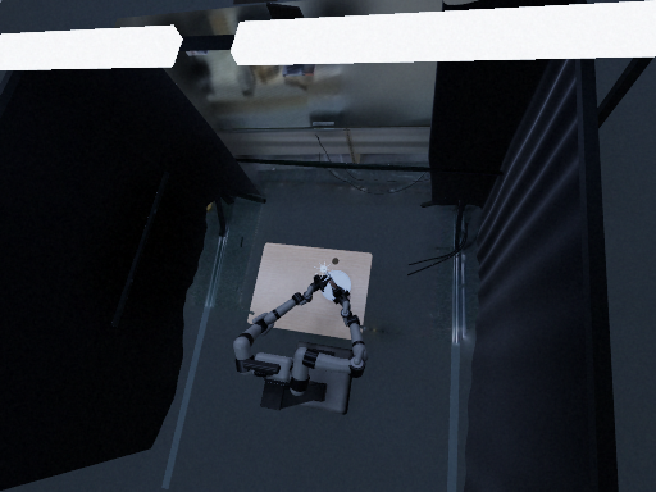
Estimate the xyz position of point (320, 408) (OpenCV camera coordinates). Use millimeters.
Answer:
(-53, 1229, 2849)

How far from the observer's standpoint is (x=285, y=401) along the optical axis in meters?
1.991

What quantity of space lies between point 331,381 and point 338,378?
2.48 inches

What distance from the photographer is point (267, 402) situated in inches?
76.05

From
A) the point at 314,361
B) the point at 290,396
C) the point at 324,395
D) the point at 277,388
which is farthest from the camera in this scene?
the point at 324,395

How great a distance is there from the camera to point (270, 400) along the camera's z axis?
6.339 ft

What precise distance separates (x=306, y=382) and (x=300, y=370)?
0.075 metres

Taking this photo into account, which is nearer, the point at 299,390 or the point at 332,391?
the point at 299,390

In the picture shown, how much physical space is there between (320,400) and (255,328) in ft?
3.354

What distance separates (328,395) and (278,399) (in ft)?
3.386

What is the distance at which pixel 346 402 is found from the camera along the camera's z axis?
9.523 ft

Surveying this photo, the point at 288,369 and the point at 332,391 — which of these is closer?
the point at 288,369

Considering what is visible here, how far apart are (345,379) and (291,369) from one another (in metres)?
1.129

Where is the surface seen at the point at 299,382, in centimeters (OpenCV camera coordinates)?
(-14.0, 66.5, 182.9)

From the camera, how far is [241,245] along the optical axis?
3.647 meters

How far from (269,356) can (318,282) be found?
0.547 meters

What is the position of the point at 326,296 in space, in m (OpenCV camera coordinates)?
(-0.013, 0.344, 2.551)

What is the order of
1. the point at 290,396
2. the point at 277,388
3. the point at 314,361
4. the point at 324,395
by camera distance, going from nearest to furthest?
1. the point at 314,361
2. the point at 277,388
3. the point at 290,396
4. the point at 324,395

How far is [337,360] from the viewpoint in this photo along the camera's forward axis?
5.931 feet

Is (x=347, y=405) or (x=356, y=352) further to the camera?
(x=347, y=405)

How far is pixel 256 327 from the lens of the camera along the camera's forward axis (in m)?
2.119

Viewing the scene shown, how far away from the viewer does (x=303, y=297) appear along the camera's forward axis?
2276mm

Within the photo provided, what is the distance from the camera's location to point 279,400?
1.924 metres
